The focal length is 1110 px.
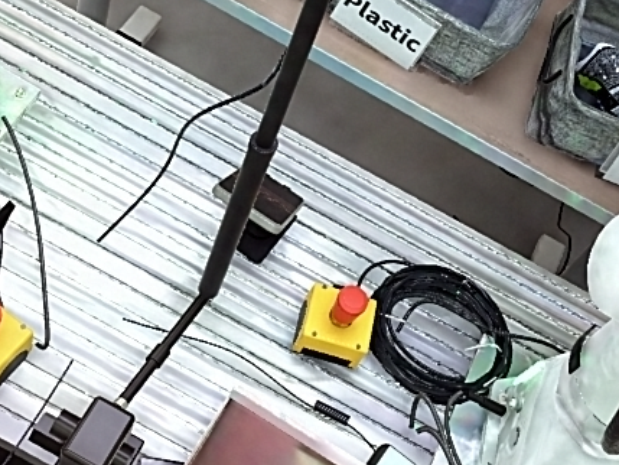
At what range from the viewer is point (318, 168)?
1.380 metres

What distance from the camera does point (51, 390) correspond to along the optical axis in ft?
3.817

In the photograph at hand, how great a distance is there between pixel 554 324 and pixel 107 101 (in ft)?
2.003

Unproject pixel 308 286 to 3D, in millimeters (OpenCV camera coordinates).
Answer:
(-1, 62, 1296)

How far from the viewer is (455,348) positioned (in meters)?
1.306

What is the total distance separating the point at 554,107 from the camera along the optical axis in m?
1.255

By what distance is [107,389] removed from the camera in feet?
3.867

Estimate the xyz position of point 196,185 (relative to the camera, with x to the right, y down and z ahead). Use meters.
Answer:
(-0.133, -0.057, 1.324)

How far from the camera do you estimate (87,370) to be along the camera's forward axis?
3.895ft

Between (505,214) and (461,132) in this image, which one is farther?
(505,214)

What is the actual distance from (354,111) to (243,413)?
1312mm

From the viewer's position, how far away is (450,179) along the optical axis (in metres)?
2.326

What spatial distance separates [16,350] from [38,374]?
0.057 meters

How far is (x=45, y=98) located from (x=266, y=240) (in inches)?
12.35

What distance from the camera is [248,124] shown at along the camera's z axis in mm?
1385

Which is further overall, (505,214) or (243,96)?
(505,214)

